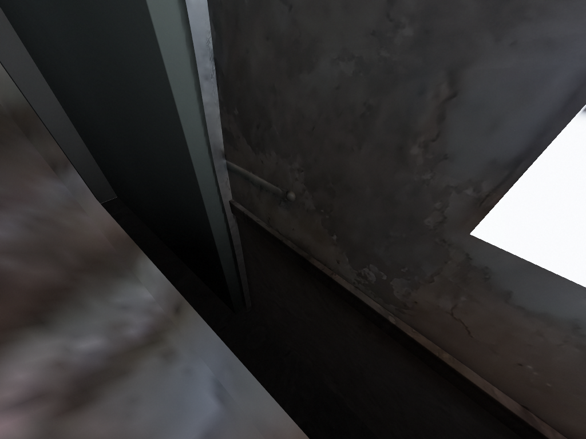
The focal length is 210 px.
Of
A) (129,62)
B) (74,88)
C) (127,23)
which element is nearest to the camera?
(127,23)

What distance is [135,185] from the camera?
1.348m

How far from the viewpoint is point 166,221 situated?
4.273 feet

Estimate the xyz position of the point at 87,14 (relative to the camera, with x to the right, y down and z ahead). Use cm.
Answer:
(-58.2, -58.1, 60.4)

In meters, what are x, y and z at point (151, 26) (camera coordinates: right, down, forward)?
(-0.297, -0.406, 0.448)

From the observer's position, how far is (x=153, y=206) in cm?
131.0

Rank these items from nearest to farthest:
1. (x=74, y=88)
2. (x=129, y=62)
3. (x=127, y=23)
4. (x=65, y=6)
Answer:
1. (x=127, y=23)
2. (x=129, y=62)
3. (x=65, y=6)
4. (x=74, y=88)

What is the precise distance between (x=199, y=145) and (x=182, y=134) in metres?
0.053

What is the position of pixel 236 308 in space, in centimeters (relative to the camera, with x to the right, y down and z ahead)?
(-35.7, 55.8, 133.8)

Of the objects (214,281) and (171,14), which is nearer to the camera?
(171,14)

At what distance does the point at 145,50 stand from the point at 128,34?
0.225ft

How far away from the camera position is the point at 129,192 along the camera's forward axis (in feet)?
5.252

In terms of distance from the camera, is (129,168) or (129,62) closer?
(129,62)

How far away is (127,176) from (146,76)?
1057 mm

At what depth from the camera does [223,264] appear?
102.1 cm

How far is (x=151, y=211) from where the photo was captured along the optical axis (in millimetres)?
1435

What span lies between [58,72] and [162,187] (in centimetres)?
93.7

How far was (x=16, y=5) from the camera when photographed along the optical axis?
1.009 metres

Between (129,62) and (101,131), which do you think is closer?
(129,62)

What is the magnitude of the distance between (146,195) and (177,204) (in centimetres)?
47.6

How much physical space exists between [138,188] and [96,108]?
46.1 centimetres

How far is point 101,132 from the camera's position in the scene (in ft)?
4.014

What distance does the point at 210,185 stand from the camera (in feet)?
2.446
